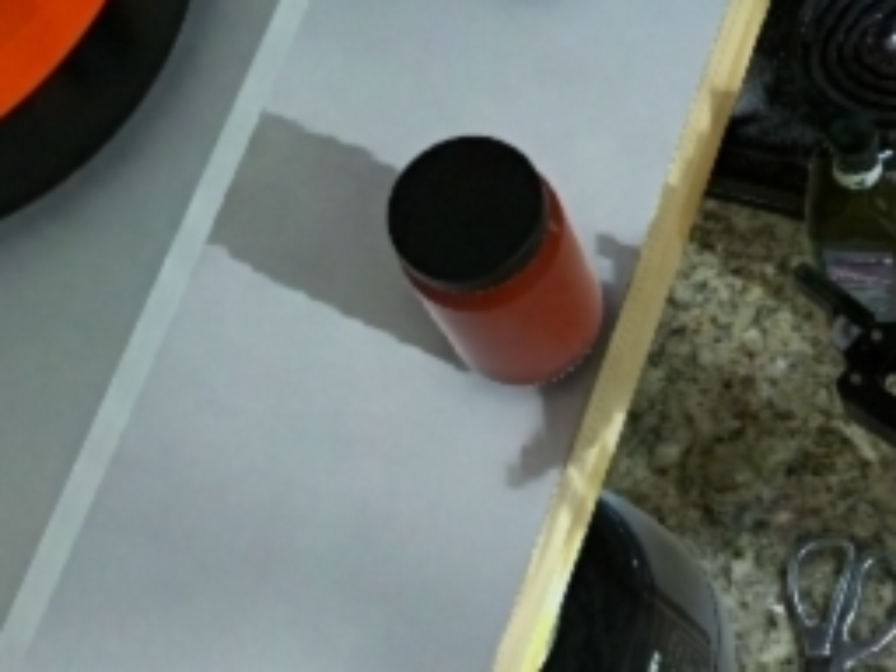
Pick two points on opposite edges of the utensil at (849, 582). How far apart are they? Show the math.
True size ≈ 9.0 cm
Edges: (839, 535), (865, 657)
Size in pixels = sqrt((865 - 839)^2 + (657 - 535)^2) = 125 px
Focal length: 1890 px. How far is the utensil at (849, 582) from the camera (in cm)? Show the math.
Depth = focal length * true size / size in pixels = 1890 * 9.0 / 125 = 136.1 cm
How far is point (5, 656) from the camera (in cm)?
54.7
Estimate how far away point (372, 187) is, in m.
0.93
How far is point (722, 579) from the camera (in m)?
1.44
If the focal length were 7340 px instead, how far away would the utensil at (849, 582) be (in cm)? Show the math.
Depth = focal length * true size / size in pixels = 7340 * 9.0 / 125 = 528.5 cm
